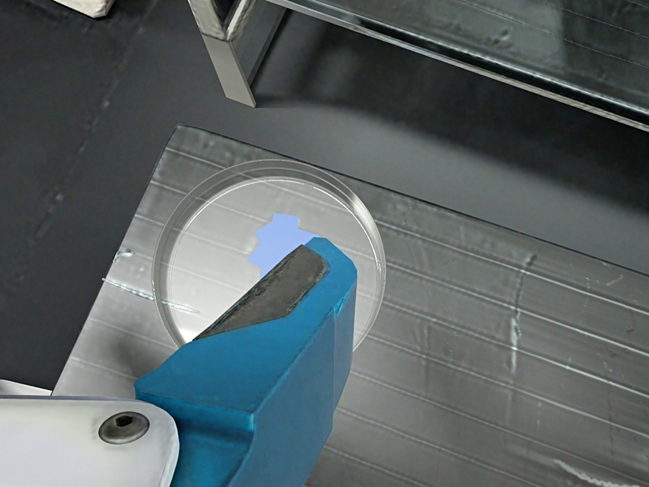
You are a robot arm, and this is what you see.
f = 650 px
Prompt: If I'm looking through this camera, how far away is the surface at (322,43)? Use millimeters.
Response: 467 millimeters

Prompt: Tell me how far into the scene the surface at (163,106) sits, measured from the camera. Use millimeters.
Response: 458 millimeters

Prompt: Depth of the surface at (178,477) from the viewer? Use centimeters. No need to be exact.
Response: 10 centimeters

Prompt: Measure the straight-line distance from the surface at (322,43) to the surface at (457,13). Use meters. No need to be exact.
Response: 0.18 meters

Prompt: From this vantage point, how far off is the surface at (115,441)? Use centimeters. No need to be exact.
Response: 10 centimeters

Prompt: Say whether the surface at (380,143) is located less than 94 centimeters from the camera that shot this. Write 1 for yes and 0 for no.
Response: 1

